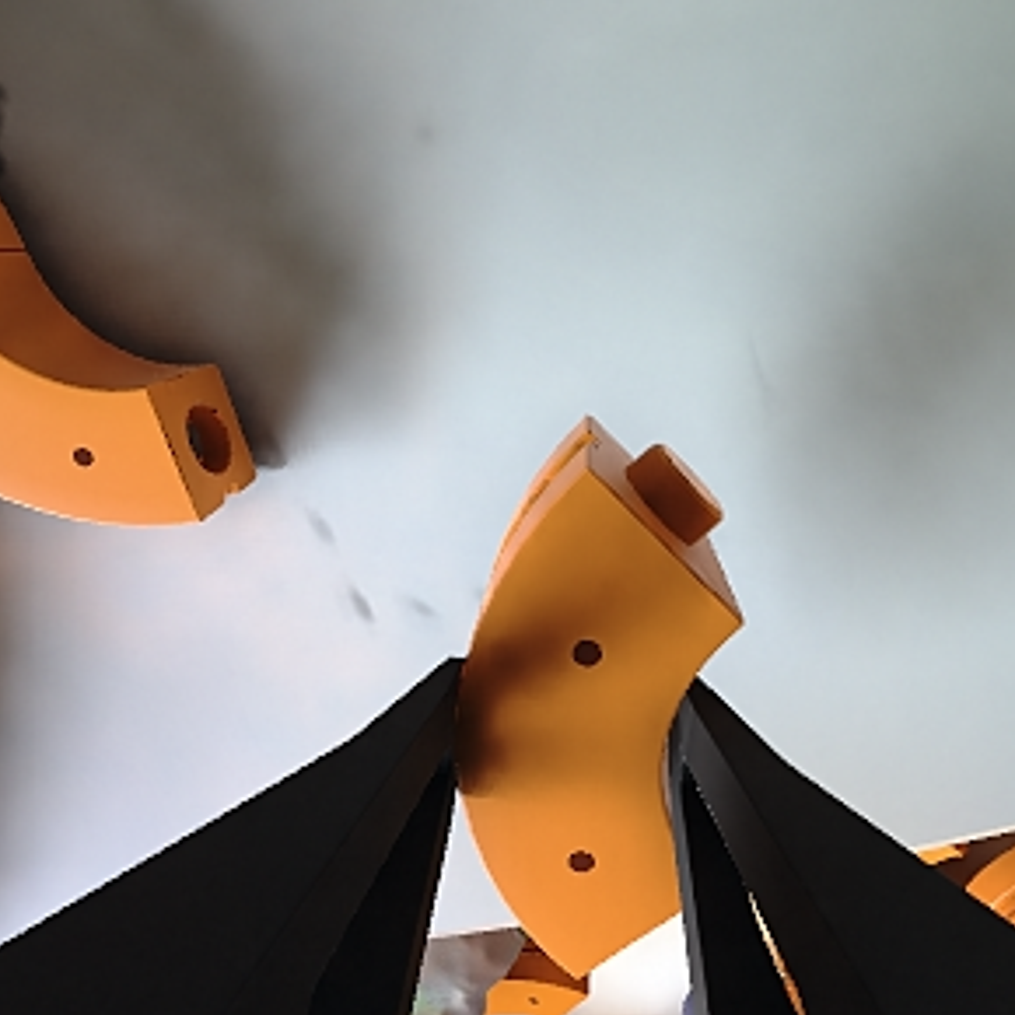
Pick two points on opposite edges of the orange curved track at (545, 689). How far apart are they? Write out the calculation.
True size ≈ 3.2 cm
Edge pixels: (462, 671), (672, 717)
Apparent size = √((672 − 462)² + (717 − 671)²) = 215 px
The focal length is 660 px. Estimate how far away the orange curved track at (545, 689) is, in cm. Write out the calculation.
Distance from the camera = focal length × true size ÷ apparent size = 660 × 3.2 ÷ 215 = 9.8 cm
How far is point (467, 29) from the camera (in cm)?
16.8
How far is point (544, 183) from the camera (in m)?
0.170
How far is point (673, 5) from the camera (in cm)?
16.7
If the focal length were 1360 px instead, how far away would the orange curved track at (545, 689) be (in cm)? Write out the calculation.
Distance from the camera = focal length × true size ÷ apparent size = 1360 × 3.2 ÷ 215 = 20.2 cm
